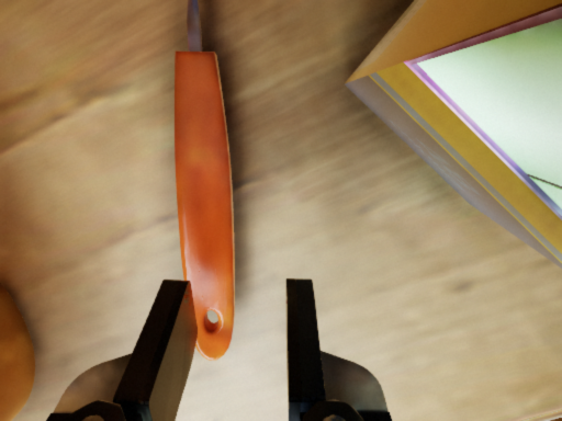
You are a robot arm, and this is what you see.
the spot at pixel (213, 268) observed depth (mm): 124
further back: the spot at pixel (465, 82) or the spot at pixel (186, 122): spot at pixel (186, 122)
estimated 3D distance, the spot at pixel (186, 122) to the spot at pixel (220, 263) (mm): 46
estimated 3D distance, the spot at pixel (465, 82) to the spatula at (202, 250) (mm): 101
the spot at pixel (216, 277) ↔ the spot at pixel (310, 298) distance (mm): 40
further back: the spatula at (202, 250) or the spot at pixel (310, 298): spatula at (202, 250)
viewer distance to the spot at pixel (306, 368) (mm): 79
